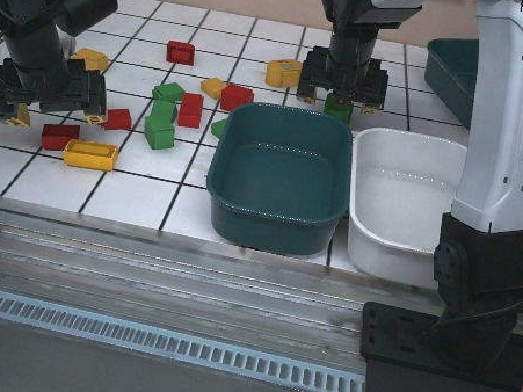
The real-world length of the long yellow toy brick at (x=86, y=151) comes to approximately 0.07m.
Along the camera's viewing axis, the rounded yellow toy brick at (x=292, y=69) is 1.06m out.
Measured across, the long yellow toy brick at (x=86, y=151) comes to 0.04m.
Measured from the camera, the green toy brick at (x=154, y=128) is 0.87m away.
